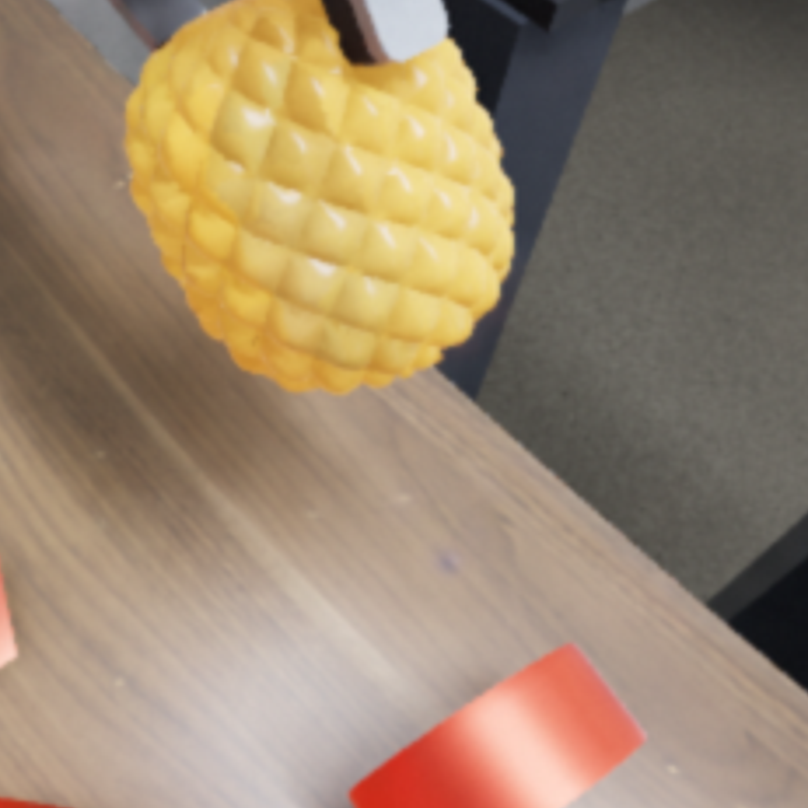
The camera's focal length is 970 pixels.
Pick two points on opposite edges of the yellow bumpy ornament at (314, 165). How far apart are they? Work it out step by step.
True size ≈ 9.1 cm
Edge pixels: (232, 0), (417, 370)
Size in pixels = √((417 - 232)² + (370 - 0)²) = 414 px
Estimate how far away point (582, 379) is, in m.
1.512
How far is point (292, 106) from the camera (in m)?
0.185
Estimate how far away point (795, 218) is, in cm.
186.7
